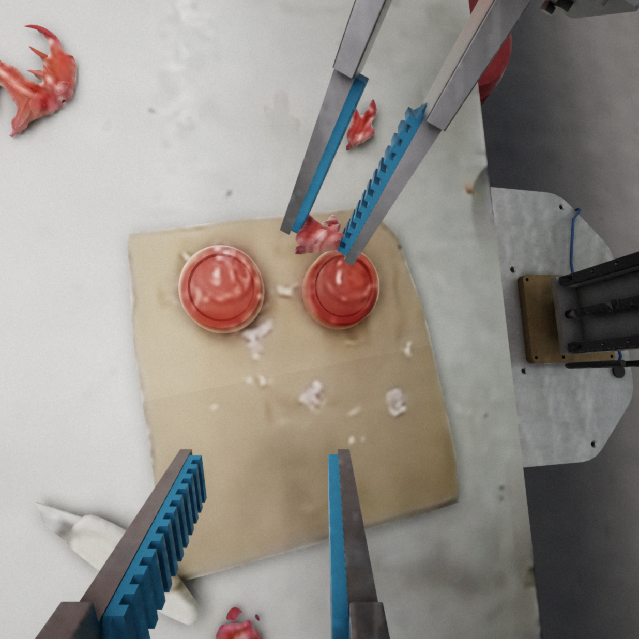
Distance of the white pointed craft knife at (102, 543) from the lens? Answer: The camera sees the white pointed craft knife at (102, 543) at a depth of 15.3 cm.
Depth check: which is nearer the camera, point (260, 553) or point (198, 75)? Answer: Of point (260, 553) and point (198, 75), nearest the camera position is point (260, 553).
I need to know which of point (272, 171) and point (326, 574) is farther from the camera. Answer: Measured from the camera, the farther of point (272, 171) and point (326, 574) is point (272, 171).
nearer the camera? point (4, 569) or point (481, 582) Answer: Between point (4, 569) and point (481, 582), the one closer to the camera is point (4, 569).
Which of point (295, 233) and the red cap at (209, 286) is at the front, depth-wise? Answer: The nearer to the camera, of point (295, 233) and the red cap at (209, 286), is the red cap at (209, 286).
